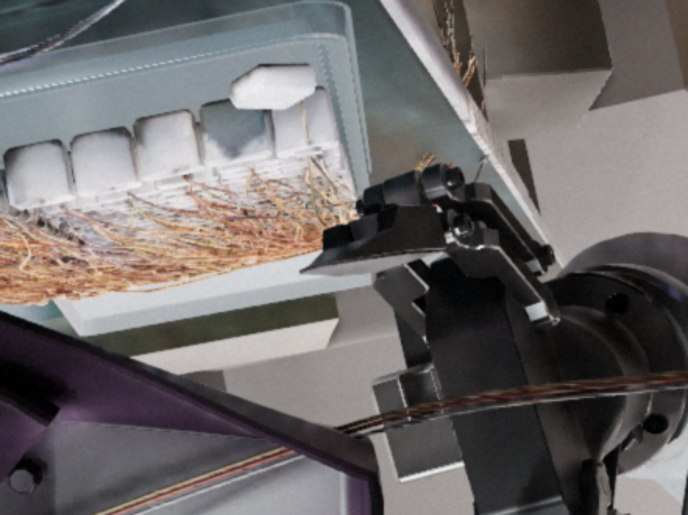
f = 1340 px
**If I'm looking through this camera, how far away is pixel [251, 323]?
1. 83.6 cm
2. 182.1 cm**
2

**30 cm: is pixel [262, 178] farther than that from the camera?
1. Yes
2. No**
1

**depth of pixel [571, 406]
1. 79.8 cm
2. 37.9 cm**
2

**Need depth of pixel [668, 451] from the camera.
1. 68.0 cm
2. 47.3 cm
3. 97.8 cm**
2

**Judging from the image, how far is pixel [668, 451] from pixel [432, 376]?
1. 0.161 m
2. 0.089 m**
2

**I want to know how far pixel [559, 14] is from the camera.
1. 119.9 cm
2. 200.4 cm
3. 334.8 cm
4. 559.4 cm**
2

